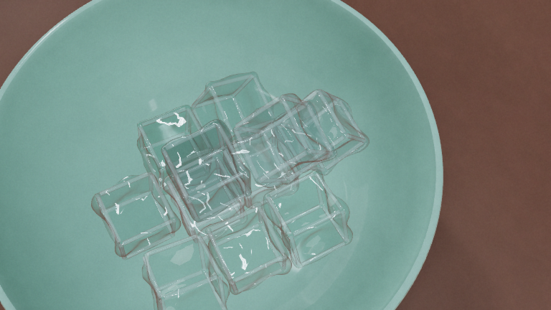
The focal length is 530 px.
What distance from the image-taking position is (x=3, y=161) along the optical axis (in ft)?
0.528

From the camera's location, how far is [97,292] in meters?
0.175

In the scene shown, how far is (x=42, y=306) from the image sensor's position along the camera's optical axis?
0.490 ft

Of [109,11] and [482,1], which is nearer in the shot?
[109,11]

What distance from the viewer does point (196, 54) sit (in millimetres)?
206

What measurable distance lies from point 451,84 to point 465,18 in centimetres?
3.8

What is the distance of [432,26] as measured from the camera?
0.805ft

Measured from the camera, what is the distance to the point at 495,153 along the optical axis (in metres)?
0.219

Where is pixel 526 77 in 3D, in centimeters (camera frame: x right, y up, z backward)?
(11.2, 3.5, -23.4)

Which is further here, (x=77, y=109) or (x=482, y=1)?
(x=482, y=1)

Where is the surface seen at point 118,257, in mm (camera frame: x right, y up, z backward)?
(-56, -37, -189)

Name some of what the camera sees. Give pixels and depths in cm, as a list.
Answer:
- ice cube [214,157]: 16.1 cm

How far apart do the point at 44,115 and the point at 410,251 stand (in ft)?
0.415

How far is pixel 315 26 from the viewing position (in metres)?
0.187

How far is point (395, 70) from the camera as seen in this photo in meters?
0.168

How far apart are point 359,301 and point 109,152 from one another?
0.353ft

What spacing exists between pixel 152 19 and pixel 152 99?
0.107 feet

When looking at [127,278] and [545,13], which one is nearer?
[127,278]
